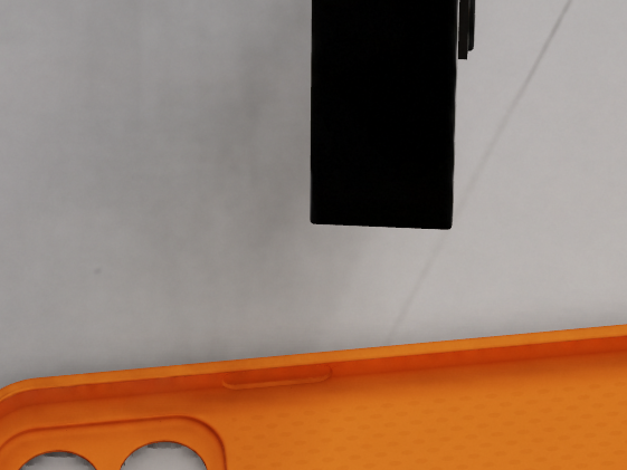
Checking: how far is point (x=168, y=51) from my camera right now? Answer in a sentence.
It's roughly 70.4 cm from the lens.
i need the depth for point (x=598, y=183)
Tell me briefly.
68.3 cm from the camera.
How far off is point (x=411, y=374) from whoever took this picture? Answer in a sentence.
It's about 65.5 cm away.
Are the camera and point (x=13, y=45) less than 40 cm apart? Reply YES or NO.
NO.
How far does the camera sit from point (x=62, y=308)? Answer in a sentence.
I'd say 67.2 cm.
